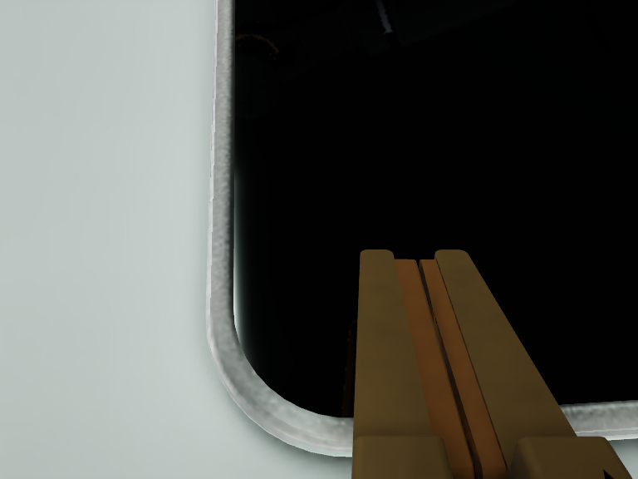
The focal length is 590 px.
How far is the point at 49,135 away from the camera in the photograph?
11.3 cm

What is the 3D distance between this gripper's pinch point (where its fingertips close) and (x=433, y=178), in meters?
0.027

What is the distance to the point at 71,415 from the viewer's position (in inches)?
3.49

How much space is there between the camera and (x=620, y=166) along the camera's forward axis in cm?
10.2

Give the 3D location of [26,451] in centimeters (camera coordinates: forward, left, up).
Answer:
(8.6, 4.3, -3.1)

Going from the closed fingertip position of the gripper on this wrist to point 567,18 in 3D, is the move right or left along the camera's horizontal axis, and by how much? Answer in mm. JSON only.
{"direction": "right", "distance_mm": 38}

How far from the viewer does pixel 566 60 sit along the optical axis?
0.373ft

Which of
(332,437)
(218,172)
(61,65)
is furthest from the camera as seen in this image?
(61,65)

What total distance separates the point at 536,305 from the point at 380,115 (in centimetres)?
4.3

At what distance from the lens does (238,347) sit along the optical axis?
8.7 cm

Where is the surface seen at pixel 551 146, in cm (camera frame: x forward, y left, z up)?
(10.4, -4.1, 1.6)

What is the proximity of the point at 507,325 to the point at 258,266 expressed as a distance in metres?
0.042

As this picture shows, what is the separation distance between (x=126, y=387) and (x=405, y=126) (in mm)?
64

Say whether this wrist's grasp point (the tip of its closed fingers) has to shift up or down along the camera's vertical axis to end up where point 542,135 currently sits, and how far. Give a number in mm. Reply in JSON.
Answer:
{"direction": "up", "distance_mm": 26}

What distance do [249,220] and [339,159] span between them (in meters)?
0.019

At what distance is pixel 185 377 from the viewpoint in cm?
9.1

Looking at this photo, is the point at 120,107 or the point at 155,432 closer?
the point at 155,432

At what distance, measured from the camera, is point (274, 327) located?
8.8 centimetres

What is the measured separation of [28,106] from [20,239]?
3.0 cm

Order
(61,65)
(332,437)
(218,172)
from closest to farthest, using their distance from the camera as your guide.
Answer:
(332,437), (218,172), (61,65)

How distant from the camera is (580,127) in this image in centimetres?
10.6

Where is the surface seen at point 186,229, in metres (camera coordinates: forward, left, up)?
(0.104, 0.023, 0.002)

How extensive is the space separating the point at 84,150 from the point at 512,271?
0.263 feet

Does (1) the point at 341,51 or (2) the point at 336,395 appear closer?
(2) the point at 336,395

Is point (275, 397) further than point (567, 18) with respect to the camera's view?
No

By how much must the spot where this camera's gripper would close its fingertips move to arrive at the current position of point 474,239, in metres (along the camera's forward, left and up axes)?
(0.014, -0.013, 0.008)

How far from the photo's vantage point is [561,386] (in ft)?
0.275
